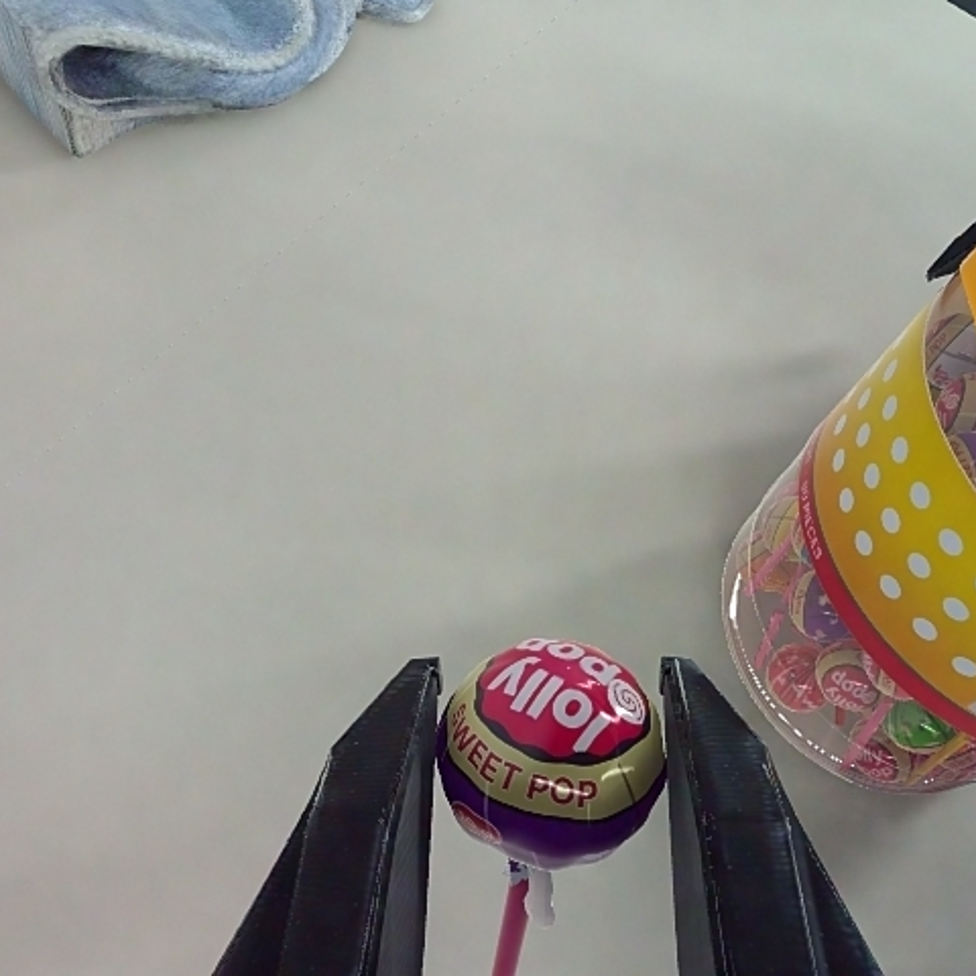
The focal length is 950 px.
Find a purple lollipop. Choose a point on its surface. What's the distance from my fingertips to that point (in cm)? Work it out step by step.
Where the fingertips would meet: at (550, 672), depth ~ 11.7 cm
Purple lollipop: at (517, 755), depth ~ 9.8 cm
Ahead = object depth - fingertip depth = 9.8 - 11.7 = -1.9 cm
Right of the fingertips ~ -0.3 cm
Down from the fingertips ~ 0.5 cm
Straight-line distance = sqrt(ahead**2 + right**2 + down**2) = sqrt((-1.9)**2 + (-0.3)**2 + 0.5**2) = 2.0 cm
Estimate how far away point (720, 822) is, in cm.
8.5
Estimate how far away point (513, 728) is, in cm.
9.9
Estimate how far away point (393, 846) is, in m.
0.086
